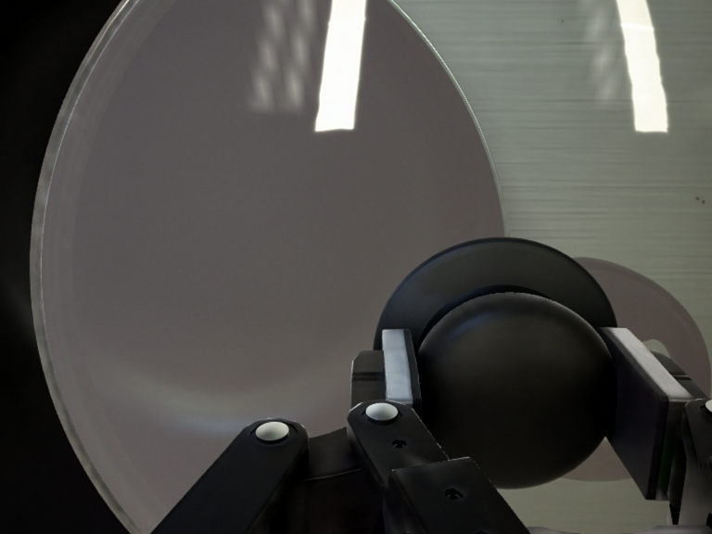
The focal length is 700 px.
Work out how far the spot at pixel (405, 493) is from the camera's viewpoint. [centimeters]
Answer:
Somewhere near 9.2 cm.
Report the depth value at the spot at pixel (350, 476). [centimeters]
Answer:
That's 11.4 cm.
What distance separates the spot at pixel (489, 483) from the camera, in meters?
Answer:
That's 0.094 m.
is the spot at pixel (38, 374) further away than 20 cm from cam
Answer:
yes
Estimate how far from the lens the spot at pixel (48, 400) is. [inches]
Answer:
About 13.2 in from the camera.
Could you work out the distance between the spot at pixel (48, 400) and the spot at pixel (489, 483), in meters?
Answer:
Around 0.296 m.
